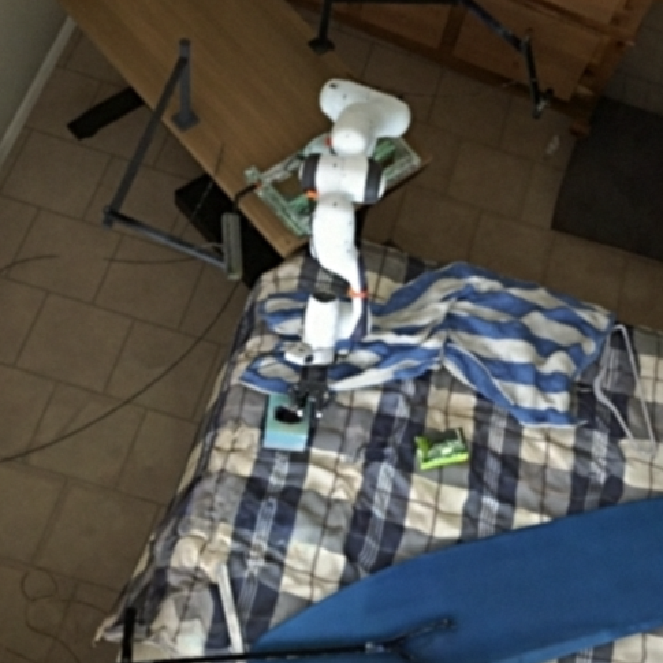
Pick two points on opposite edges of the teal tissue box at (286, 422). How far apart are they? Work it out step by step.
Actual size ≈ 11.2 cm
Opposite edges: (266, 420), (308, 425)
Size in the image = √((308 − 266)² + (425 − 420)²) = 42 px
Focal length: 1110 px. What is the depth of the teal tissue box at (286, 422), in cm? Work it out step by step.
Depth = focal length × actual size ÷ size in the image = 1110 × 11.2 ÷ 42 = 296.0 cm
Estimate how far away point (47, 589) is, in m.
3.438
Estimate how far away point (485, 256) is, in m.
4.314
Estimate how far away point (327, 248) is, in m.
2.828
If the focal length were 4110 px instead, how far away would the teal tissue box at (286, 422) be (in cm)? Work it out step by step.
Depth = focal length × actual size ÷ size in the image = 4110 × 11.2 ÷ 42 = 1096.0 cm
